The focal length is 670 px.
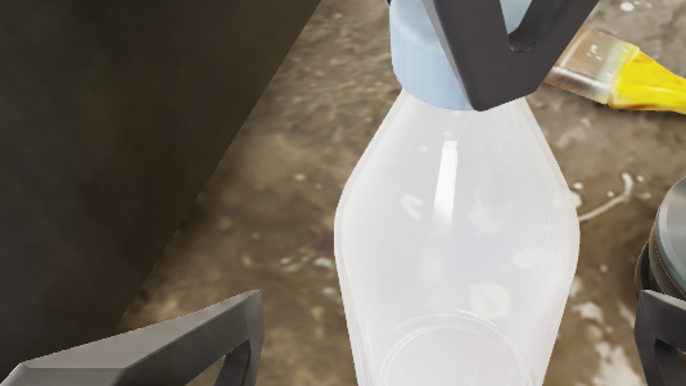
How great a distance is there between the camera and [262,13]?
34.3 cm

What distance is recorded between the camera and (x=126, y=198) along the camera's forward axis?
0.267 meters

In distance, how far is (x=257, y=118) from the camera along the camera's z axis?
391mm

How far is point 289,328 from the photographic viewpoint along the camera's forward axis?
300mm

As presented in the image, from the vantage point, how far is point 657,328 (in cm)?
15.6

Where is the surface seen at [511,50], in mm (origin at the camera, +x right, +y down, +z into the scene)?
(30, -25, 115)

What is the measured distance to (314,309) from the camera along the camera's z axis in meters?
0.305

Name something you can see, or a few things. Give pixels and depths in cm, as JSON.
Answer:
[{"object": "yellow paint brush", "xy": [596, 62], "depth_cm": 37.5}]

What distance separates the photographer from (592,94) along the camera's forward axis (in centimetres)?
37.1

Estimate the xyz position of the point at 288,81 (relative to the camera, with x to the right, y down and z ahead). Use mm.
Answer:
(-30, -68, 411)

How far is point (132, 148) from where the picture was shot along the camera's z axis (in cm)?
26.4
